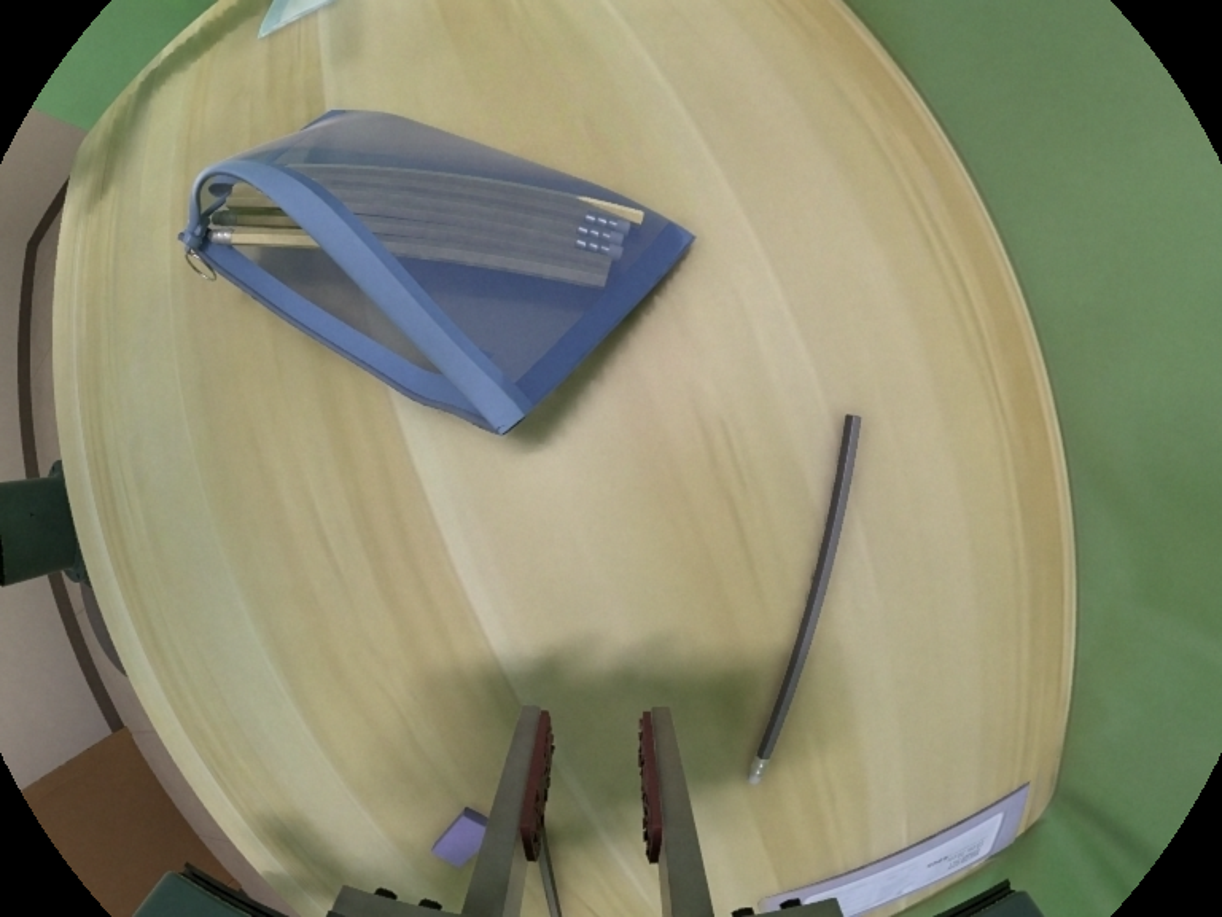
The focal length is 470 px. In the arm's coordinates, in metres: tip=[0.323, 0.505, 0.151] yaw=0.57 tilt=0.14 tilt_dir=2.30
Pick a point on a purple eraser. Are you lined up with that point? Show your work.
Purple eraser: at (457, 847)
Spot straight below the gripper: (605, 621)
Offset right in the picture ≈ -0.087 m
Offset up in the picture ≈ -0.156 m
Picture right, in the arm's axes = (cos(yaw), sin(yaw)) = (cos(0.57), sin(0.57)) = (0.842, 0.540)
Picture up, in the arm's axes = (-sin(yaw), cos(yaw)) = (-0.540, 0.842)
Move = offset right · picture right + offset up · picture up = -0.087 · (0.842, 0.540) + (-0.156) · (-0.540, 0.842) = (0.011, -0.178) m
Goal = tip + move = (0.323, 0.505) + (0.011, -0.178) = (0.334, 0.327) m
Length of the move = √(0.011² + (-0.178)²) = 0.178 m
Lined up (within 0.02 m)? 0.178 ≥ 0.02, so no
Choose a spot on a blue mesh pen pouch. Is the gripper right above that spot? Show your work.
Blue mesh pen pouch: at (462, 311)
Spot straight below the gripper: (605, 621)
Offset right in the picture ≈ -0.040 m
Offset up in the picture ≈ 0.117 m
Picture right, in the arm's axes = (cos(yaw), sin(yaw)) = (cos(0.57), sin(0.57)) = (0.842, 0.540)
Picture up, in the arm's axes = (-sin(yaw), cos(yaw)) = (-0.540, 0.842)
Move = offset right · picture right + offset up · picture up = -0.040 · (0.842, 0.540) + 0.117 · (-0.540, 0.842) = (-0.097, 0.077) m
Goal = tip + move = (0.323, 0.505) + (-0.097, 0.077) = (0.226, 0.582) m
Length of the move = √((-0.097)² + 0.077²) = 0.124 m
Lined up (within 0.02 m)? 0.124 ≥ 0.02, so no
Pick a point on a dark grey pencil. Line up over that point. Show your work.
Dark grey pencil: at (831, 534)
Spot straight below the gripper: (605, 621)
Offset right in the picture ≈ 0.096 m
Offset up in the picture ≈ 0.039 m
Picture right, in the arm's axes = (cos(yaw), sin(yaw)) = (cos(0.57), sin(0.57)) = (0.842, 0.540)
Picture up, in the arm's axes = (-sin(yaw), cos(yaw)) = (-0.540, 0.842)
Move = offset right · picture right + offset up · picture up = 0.096 · (0.842, 0.540) + 0.039 · (-0.540, 0.842) = (0.060, 0.085) m
Goal = tip + move = (0.323, 0.505) + (0.060, 0.085) = (0.383, 0.590) m
Length of the move = √(0.060² + 0.085²) = 0.104 m
Already lined up (within 0.02 m)? 0.104 ≥ 0.02, so no
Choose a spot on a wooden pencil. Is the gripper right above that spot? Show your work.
Wooden pencil: at (284, 218)
Spot straight below the gripper: (605, 621)
Offset right in the picture ≈ -0.133 m
Offset up in the picture ≈ 0.173 m
Picture right, in the arm's axes = (cos(yaw), sin(yaw)) = (cos(0.57), sin(0.57)) = (0.842, 0.540)
Picture up, in the arm's axes = (-sin(yaw), cos(yaw)) = (-0.540, 0.842)
Move = offset right · picture right + offset up · picture up = -0.133 · (0.842, 0.540) + 0.173 · (-0.540, 0.842) = (-0.205, 0.074) m
Goal = tip + move = (0.323, 0.505) + (-0.205, 0.074) = (0.118, 0.579) m
Length of the move = √((-0.205)² + 0.074²) = 0.218 m
Lined up (within 0.02 m)? 0.218 ≥ 0.02, so no
